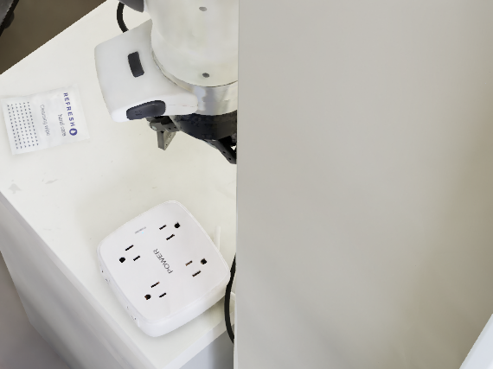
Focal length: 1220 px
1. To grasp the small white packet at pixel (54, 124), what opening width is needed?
About 0.08 m across.
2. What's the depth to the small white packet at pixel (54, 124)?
Looks like 1.25 m.
